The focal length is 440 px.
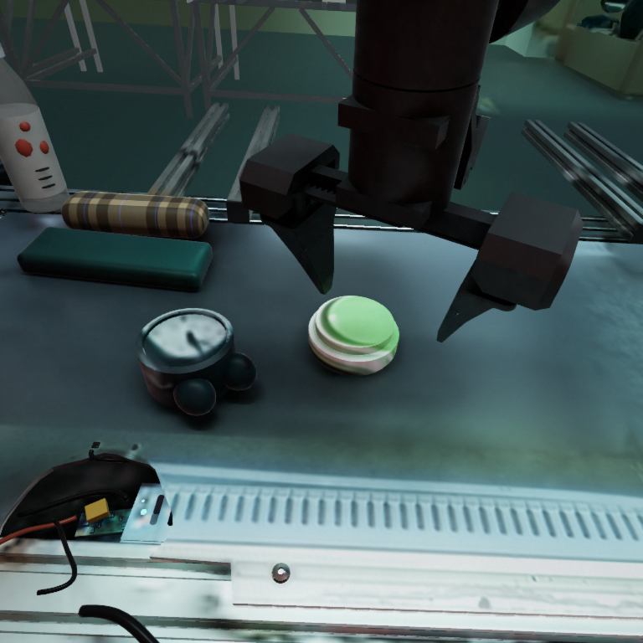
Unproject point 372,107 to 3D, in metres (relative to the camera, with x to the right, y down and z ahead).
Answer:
(0.023, -0.094, 0.191)

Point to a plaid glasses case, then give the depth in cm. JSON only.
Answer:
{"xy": [84, 211], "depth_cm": 51.9}

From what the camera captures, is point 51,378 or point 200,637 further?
point 51,378

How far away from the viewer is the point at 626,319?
0.466m

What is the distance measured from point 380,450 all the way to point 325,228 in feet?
0.560

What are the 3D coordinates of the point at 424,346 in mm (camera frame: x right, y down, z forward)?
(100, 24, 420)

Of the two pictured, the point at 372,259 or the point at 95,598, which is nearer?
the point at 95,598

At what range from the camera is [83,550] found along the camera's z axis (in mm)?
272

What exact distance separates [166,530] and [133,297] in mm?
253

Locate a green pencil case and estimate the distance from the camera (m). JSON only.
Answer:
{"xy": [67, 261], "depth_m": 0.461}

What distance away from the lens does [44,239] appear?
490mm

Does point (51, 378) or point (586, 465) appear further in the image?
point (51, 378)

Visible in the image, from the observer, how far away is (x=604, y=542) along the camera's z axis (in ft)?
0.939

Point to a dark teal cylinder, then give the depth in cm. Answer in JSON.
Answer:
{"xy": [202, 371], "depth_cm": 32.5}

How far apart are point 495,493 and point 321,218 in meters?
0.227

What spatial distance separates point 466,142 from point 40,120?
1.775ft

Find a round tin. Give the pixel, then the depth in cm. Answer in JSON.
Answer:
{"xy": [348, 344], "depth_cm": 37.2}

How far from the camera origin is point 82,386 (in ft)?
1.195

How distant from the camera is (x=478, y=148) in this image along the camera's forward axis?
268 millimetres

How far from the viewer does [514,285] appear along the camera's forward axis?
0.206 meters

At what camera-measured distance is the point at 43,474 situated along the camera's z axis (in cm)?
30.5
